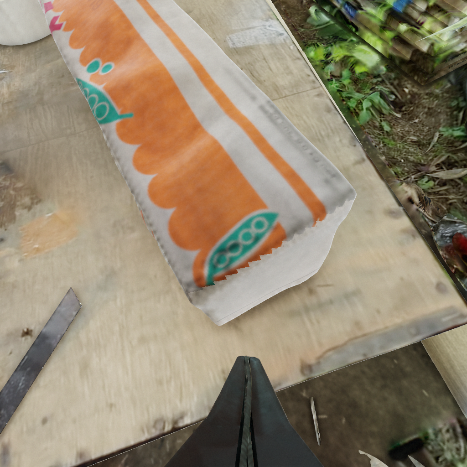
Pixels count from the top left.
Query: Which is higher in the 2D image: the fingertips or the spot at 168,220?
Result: The spot at 168,220 is higher in the 2D image.
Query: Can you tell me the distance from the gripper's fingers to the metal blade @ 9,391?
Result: Around 8.0 in, I'd say.
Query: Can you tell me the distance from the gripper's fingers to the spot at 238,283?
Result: Around 1.9 in, I'd say.
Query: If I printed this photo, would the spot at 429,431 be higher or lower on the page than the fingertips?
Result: In the photo, the spot at 429,431 appears lower than the fingertips.
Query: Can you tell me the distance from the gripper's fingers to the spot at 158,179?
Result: Around 3.9 in, I'd say.
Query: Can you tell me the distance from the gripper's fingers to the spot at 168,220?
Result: Around 3.0 in, I'd say.
